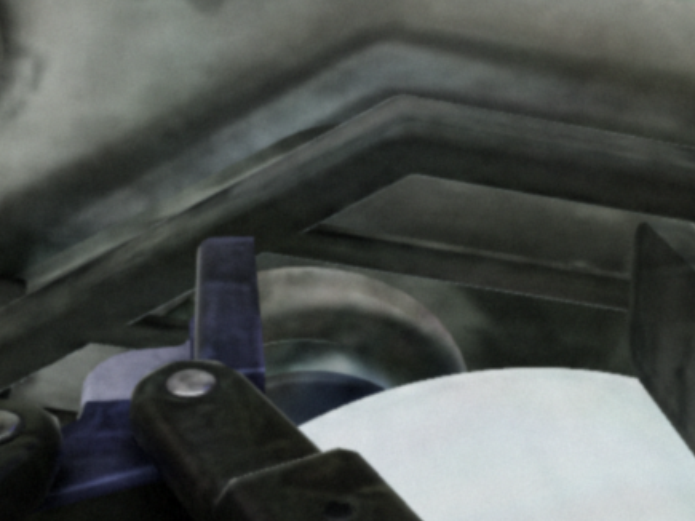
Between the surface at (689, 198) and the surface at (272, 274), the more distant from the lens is the surface at (272, 274).
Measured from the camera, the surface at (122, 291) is 315 mm away.
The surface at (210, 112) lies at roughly 333 mm from the camera.
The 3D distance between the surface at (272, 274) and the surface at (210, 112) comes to 71 mm.
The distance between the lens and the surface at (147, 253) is 314 mm.
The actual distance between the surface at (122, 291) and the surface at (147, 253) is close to 12 mm.
